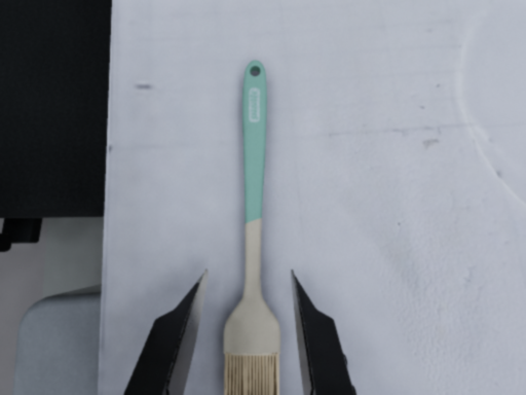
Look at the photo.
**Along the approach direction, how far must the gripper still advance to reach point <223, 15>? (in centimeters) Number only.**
12.6

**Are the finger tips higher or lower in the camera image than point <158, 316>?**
higher

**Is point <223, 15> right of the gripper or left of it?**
left

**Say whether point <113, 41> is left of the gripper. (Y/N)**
Y

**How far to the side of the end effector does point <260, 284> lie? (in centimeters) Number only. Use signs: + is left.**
-0.5

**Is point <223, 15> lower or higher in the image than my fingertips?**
higher

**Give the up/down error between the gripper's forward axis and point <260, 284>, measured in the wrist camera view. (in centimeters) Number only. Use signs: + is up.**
-1.9

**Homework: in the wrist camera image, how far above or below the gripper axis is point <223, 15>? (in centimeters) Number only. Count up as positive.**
+12.3

